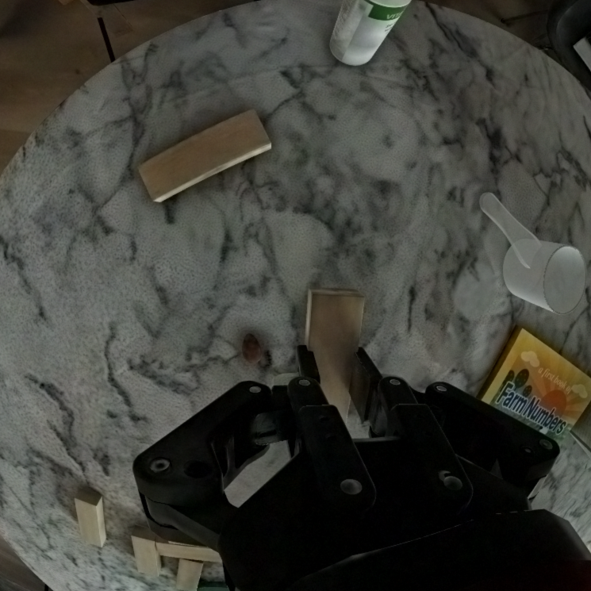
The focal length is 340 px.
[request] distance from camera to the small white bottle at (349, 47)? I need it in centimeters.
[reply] Approximately 16cm
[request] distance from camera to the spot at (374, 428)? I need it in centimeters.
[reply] Approximately 13cm
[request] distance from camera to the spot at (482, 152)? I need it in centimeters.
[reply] Approximately 20cm
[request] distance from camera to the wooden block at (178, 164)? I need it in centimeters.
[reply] Approximately 18cm
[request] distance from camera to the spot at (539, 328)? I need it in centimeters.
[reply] Approximately 23cm
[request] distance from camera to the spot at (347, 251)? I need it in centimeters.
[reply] Approximately 21cm
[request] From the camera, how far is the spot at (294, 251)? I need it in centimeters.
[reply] Approximately 21cm
